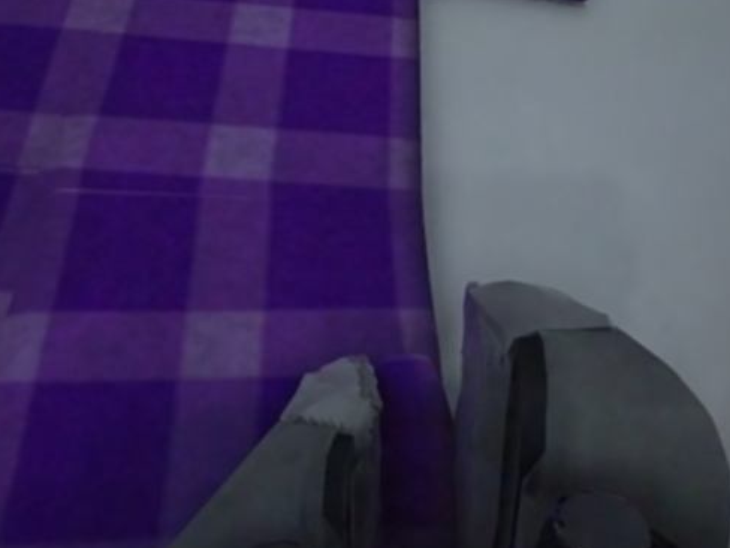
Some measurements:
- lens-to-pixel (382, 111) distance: 13.0 cm.
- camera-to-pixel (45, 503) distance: 9.5 cm.
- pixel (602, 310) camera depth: 12.3 cm.
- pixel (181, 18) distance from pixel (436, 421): 11.7 cm.
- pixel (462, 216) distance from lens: 12.9 cm.
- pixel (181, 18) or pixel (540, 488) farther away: Pixel (181, 18).
